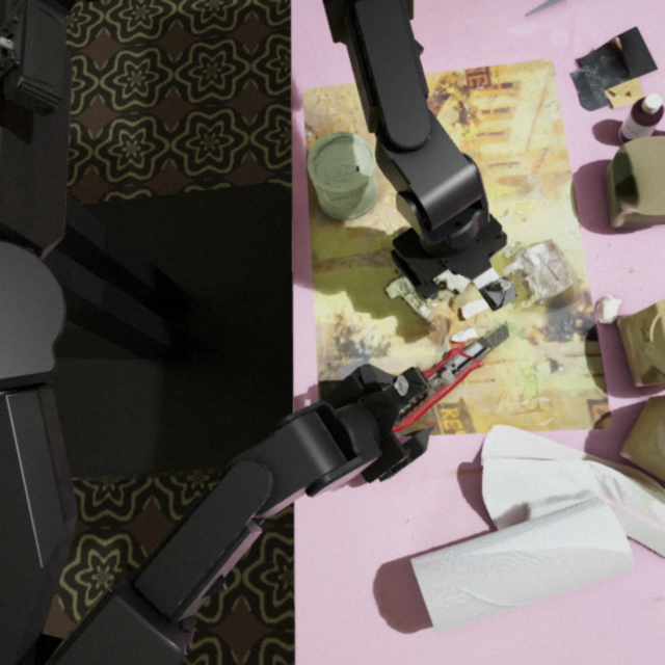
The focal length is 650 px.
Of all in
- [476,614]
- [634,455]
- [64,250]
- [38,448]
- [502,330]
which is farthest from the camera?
[64,250]

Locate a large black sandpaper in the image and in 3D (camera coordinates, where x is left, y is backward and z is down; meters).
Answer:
(613, 57), at (-0.362, -0.834, -0.354)

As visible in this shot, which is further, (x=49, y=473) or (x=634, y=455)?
(x=634, y=455)

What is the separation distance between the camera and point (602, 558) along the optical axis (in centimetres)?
62.8

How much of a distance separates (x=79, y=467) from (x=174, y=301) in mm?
387

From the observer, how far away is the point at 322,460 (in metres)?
0.59

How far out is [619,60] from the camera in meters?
0.83

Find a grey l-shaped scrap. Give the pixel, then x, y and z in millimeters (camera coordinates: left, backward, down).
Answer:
(405, 288), at (-90, -794, -54)

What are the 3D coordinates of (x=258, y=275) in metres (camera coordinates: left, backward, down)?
(0.157, -1.364, -0.119)

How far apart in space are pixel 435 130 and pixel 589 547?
426 millimetres

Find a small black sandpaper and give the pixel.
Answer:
[589,99]

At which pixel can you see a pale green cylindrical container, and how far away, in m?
(355, 192), 0.759 m

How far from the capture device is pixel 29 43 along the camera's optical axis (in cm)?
52.9

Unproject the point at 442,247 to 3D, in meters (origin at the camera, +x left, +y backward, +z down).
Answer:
(-0.112, -0.663, -0.087)

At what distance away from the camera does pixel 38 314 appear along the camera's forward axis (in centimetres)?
57.6

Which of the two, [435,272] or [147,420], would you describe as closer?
[435,272]

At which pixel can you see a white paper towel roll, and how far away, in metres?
(558, 542), 0.637 metres

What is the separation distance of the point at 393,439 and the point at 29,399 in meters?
0.34

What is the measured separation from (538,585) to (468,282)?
0.34m

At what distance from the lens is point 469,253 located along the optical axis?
26.49 inches

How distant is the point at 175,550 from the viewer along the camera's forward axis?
564 millimetres

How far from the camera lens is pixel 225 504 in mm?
572
